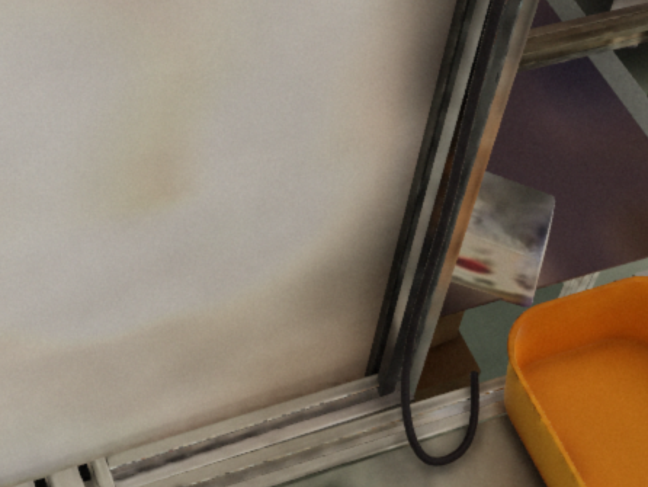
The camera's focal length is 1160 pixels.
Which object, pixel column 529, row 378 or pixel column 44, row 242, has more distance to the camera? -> Pixel column 529, row 378
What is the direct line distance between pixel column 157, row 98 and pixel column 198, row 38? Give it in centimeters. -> 3.9 cm
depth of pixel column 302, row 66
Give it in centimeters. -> 59.1 cm
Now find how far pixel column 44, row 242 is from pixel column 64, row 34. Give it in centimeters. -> 14.1 cm
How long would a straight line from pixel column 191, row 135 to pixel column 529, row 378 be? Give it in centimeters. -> 39.0 cm
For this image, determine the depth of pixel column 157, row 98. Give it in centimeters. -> 56.7 cm
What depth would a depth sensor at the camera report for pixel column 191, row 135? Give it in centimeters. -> 59.8 cm
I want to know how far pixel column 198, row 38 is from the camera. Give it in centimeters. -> 54.7 cm
